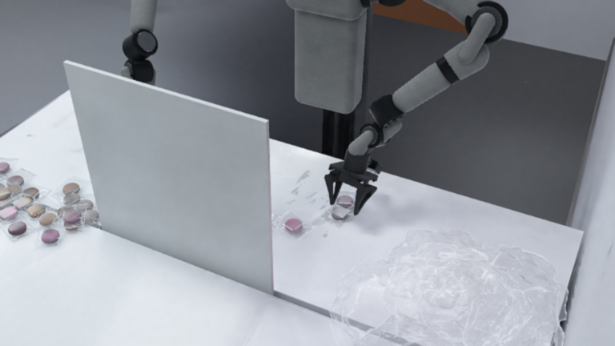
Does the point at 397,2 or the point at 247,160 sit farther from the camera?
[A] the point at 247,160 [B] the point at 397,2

B

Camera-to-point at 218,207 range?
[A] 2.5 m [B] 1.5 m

B

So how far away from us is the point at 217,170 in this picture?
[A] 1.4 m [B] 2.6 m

A

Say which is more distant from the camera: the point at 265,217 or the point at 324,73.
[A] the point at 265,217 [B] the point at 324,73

B

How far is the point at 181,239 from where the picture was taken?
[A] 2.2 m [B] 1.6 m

B

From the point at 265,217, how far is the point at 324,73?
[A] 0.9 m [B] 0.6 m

B

